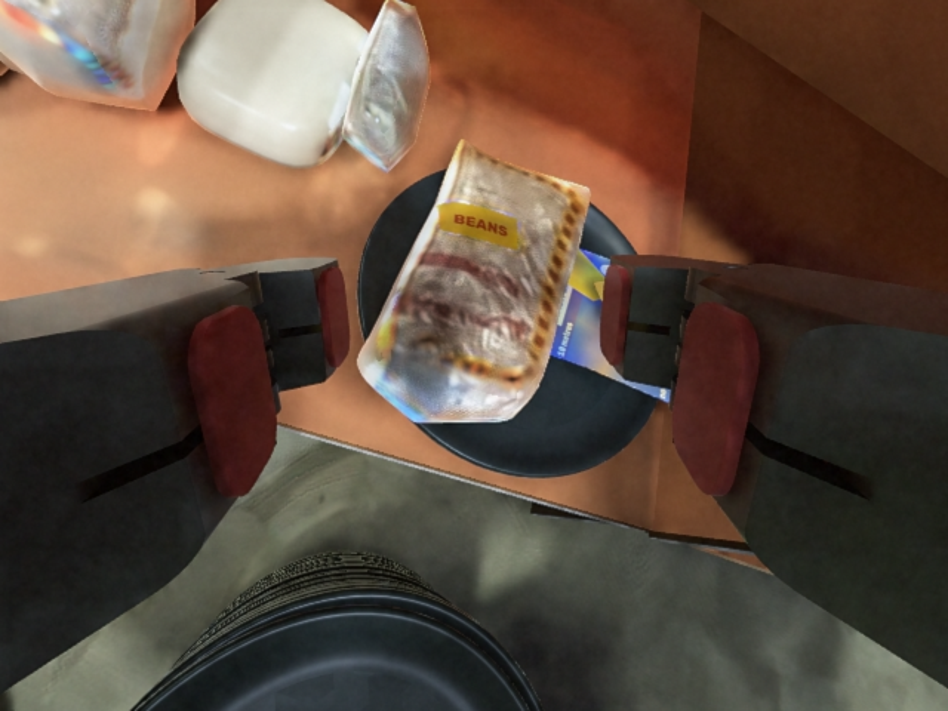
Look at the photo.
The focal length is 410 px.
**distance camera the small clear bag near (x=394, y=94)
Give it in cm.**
27.3cm.

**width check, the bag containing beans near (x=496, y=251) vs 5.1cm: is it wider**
Yes.

